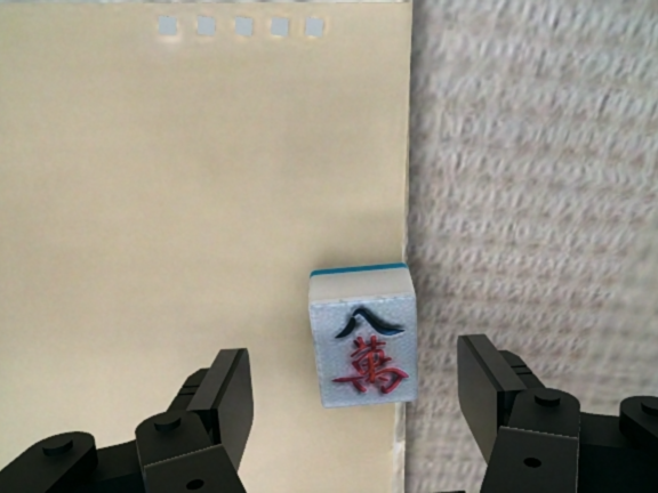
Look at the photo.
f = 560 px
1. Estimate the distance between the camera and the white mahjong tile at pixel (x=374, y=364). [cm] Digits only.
17.5
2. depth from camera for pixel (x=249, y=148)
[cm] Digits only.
16.3
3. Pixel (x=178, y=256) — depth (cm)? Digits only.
17.9
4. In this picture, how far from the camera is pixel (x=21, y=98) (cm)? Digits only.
15.7
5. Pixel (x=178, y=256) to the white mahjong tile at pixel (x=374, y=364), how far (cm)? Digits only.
7.0
